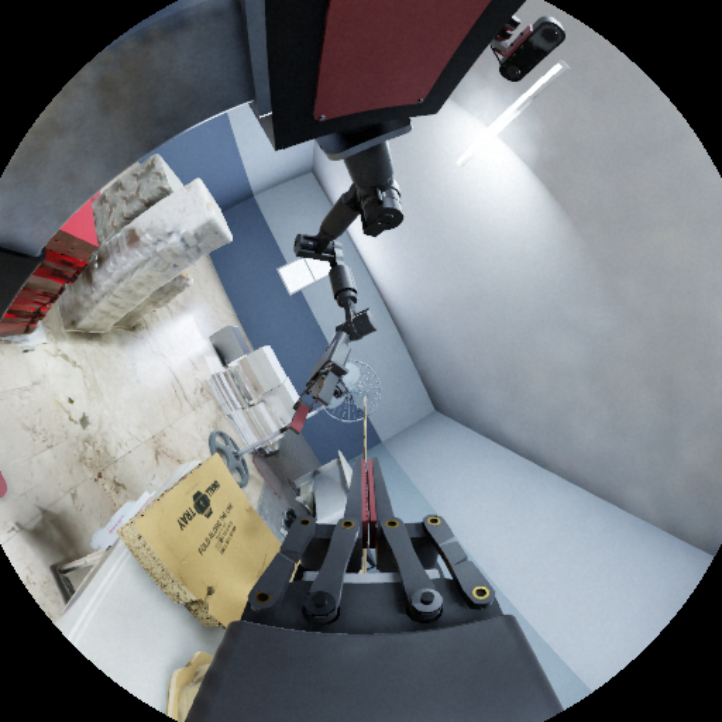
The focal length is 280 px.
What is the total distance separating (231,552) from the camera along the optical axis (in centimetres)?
28.2

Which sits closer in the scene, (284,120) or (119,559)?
(119,559)

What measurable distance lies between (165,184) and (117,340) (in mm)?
951

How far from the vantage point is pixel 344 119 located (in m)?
0.263

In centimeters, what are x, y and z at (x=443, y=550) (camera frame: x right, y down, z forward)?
(3.3, 7.6, 9.1)

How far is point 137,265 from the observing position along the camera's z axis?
81.6 cm

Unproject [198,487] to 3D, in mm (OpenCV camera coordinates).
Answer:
(-220, 171, 306)

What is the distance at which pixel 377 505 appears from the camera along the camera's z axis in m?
0.133

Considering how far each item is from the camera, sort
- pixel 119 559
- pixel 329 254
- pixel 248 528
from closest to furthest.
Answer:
pixel 119 559 < pixel 248 528 < pixel 329 254

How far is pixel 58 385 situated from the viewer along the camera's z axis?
25.09 inches

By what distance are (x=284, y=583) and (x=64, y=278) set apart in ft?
3.571

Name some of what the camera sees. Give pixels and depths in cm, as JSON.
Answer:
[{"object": "brown cardboard blank", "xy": [219, 546], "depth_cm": 26.6}, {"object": "grey pedestal fan", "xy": [356, 395], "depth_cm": 187.6}]

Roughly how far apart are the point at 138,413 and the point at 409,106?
1.659 meters

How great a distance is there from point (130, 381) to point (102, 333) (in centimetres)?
32.0

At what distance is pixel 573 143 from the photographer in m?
0.859

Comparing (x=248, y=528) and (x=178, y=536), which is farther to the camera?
(x=248, y=528)

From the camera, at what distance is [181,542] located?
0.211 metres

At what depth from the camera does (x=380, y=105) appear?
249mm
